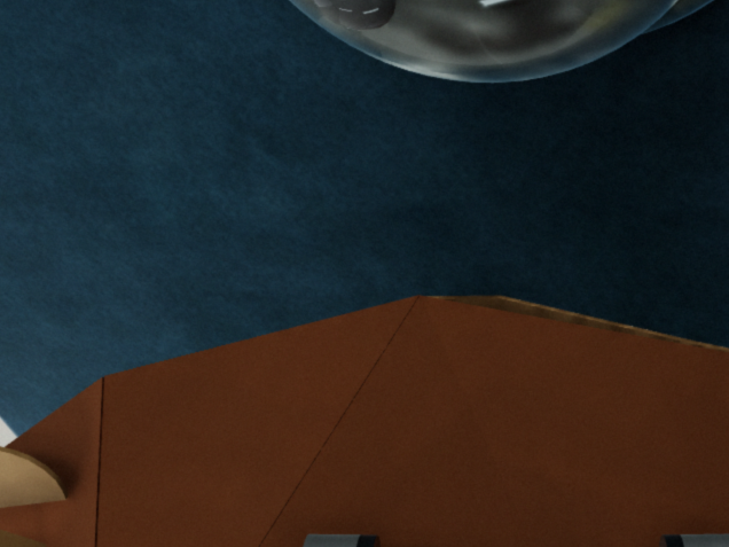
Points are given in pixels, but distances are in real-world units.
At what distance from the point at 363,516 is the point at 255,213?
111 millimetres

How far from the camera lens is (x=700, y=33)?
0.188m

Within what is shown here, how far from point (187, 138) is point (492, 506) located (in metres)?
0.117

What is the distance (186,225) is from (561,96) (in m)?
0.089

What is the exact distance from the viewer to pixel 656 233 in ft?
0.719

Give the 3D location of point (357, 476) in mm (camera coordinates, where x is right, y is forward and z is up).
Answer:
(-1, 157, -23)

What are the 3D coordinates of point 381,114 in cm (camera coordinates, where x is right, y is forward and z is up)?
(0.3, 22.5, 2.6)

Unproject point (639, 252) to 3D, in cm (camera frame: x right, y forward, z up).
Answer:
(4.6, 22.4, 0.3)

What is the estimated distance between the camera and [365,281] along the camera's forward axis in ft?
0.846

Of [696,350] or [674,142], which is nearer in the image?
[696,350]

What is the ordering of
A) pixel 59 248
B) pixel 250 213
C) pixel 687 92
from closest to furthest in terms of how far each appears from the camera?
pixel 687 92 → pixel 250 213 → pixel 59 248

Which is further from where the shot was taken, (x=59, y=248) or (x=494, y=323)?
(x=59, y=248)

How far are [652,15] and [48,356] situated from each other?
202 mm

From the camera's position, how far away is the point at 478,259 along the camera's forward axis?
0.790ft

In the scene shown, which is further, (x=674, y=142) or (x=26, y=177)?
(x=26, y=177)

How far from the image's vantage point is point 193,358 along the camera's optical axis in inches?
6.96

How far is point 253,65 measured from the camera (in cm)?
22.8

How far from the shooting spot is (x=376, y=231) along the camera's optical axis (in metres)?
0.246

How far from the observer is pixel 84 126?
10.13 inches

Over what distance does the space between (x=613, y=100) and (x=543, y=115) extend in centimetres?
1.2

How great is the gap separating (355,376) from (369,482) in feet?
0.053

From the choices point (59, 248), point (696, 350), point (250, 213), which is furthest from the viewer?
point (59, 248)

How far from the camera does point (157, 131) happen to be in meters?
0.250
